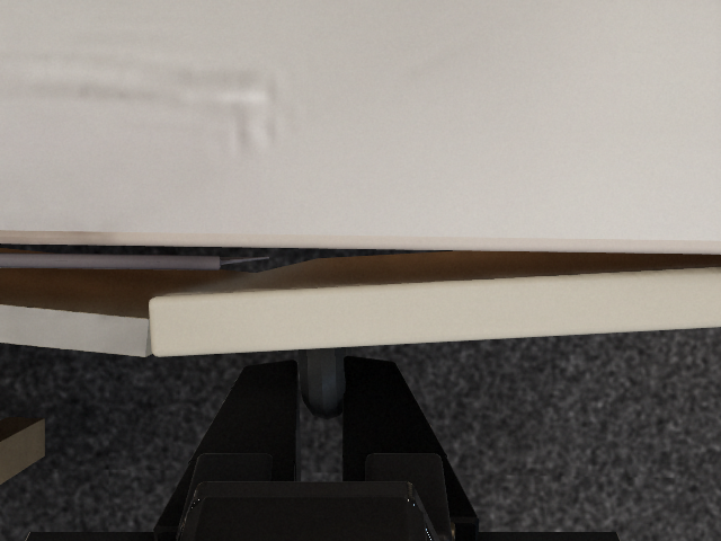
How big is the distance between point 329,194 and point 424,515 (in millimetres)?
43

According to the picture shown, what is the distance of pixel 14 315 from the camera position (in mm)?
209

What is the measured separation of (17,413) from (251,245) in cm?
60.1

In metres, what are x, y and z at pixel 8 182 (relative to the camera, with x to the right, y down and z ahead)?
(-0.047, -0.012, 0.110)

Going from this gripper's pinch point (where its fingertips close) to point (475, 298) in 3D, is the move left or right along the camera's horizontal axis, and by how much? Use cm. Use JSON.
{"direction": "right", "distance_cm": 2.4}

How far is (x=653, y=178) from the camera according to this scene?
0.110 metres

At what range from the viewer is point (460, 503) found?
0.446 feet

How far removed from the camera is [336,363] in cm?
15.6

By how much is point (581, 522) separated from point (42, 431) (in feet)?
1.393

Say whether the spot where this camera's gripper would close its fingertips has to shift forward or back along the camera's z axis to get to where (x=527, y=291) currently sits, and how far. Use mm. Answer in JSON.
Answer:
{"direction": "back", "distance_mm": 52}

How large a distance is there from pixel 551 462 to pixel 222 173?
1.911 feet

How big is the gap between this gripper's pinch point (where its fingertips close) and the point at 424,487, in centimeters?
4.3

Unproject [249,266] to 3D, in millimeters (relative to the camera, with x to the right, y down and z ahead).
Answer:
(-86, -3, 641)

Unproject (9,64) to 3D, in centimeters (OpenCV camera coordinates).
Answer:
(-4.7, -2.7, 11.0)

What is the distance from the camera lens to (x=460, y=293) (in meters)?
0.122

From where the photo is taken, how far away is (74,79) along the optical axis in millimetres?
110

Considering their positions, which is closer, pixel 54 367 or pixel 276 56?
pixel 276 56

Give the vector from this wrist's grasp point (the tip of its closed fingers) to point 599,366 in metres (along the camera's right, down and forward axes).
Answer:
(0.193, 0.041, 0.468)

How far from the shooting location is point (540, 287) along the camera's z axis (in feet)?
0.399

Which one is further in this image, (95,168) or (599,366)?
(599,366)

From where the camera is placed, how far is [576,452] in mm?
644

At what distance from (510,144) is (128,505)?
23.90 inches

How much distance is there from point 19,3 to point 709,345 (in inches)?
24.60

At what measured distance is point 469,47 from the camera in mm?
110
